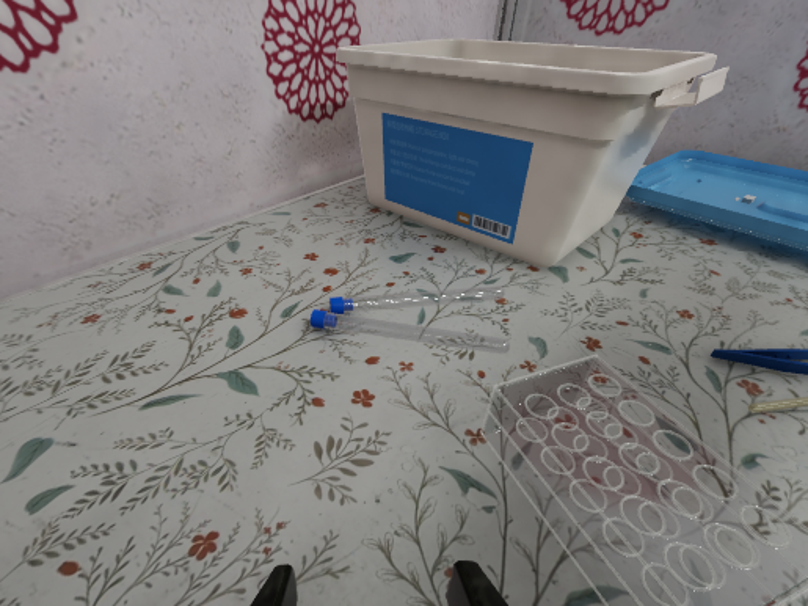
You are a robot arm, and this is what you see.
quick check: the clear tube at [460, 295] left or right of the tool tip right
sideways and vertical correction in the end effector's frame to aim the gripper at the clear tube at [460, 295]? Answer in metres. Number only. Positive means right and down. 0.085, 0.017
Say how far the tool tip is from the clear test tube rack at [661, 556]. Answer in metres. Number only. 0.135
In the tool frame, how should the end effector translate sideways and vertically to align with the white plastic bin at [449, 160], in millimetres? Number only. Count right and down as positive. 89, -96
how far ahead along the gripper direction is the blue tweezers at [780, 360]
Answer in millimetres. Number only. 201
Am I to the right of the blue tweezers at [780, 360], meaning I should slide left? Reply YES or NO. NO
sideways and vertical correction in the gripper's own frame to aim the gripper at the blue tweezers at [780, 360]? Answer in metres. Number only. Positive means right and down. 0.305, 0.042
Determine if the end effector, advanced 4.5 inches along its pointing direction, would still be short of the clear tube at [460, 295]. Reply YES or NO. YES
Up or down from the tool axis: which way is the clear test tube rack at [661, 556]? down
